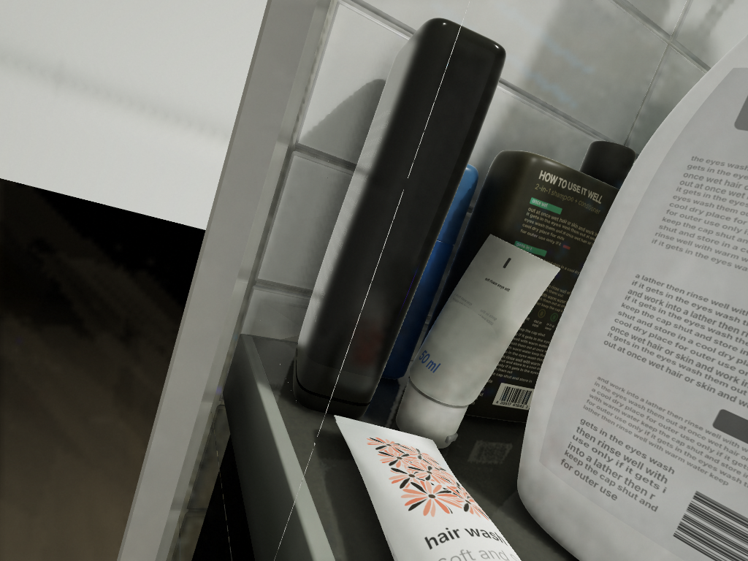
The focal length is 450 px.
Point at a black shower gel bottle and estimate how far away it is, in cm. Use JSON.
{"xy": [356, 262], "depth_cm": 17.8}
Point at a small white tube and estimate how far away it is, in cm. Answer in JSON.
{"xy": [450, 386], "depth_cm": 18.7}
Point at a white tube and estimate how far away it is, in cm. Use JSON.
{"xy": [419, 472], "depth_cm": 13.9}
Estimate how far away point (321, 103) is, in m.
0.227
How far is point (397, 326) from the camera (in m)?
0.189
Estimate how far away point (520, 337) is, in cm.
23.3
